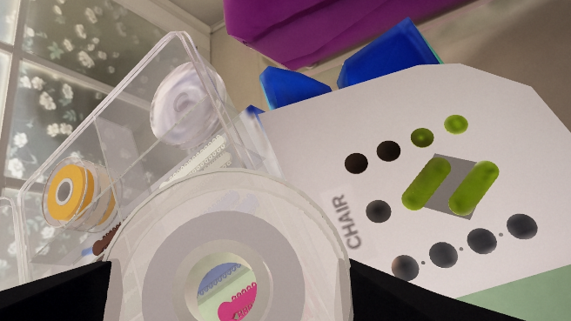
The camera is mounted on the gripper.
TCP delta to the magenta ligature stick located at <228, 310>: Left 0.9 cm; down 9.1 cm; forward 11.4 cm
